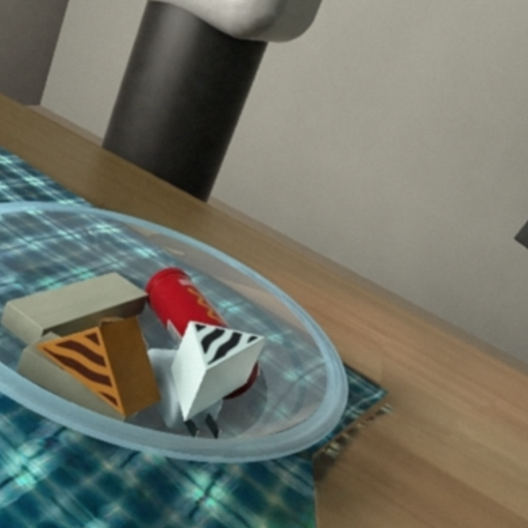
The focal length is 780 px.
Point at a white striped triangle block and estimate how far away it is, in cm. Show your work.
Position in the image: (212, 350)
Edge pixels: (192, 417), (227, 329)
Size in the image = √((227 − 192)² + (417 − 329)²) = 95 px
Physical size ≈ 4.6 cm
Depth = focal length × physical size / size in the image = 780 × 4.6 / 95 = 37.8 cm
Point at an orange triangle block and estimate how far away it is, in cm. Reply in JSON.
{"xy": [116, 381], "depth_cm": 34.1}
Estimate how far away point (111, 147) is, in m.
0.80
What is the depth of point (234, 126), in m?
0.80
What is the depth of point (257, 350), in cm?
37.9
